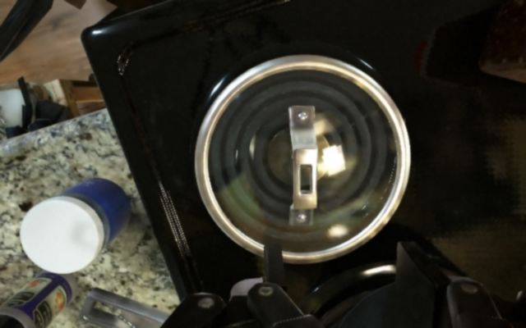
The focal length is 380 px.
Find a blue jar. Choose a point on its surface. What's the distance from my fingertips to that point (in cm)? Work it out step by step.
Where the fingertips would meet: pixel (336, 262), depth ≈ 16.8 cm
Blue jar: pixel (113, 198), depth ≈ 36.3 cm
Forward = object depth - fingertip depth = 36.3 - 16.8 = 19.5 cm
Right of the fingertips ≈ -17.5 cm
Down from the fingertips ≈ -1.1 cm
Total distance = √(forward² + right² + down²) = √(19.5² + (-17.5)² + (-1.1)²) = 26.2 cm
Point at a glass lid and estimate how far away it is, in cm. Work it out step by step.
Location: (318, 196)
Edge pixels: (226, 234), (378, 83)
Span in the image = √((378 - 226)² + (234 - 83)²) = 214 px
Physical span ≈ 17.6 cm
Distance from the camera = focal length · physical span / span in the image = 380 · 17.6 / 214 = 31.3 cm
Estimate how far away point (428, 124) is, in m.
0.33
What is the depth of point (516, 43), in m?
0.27
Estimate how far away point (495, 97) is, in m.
0.32
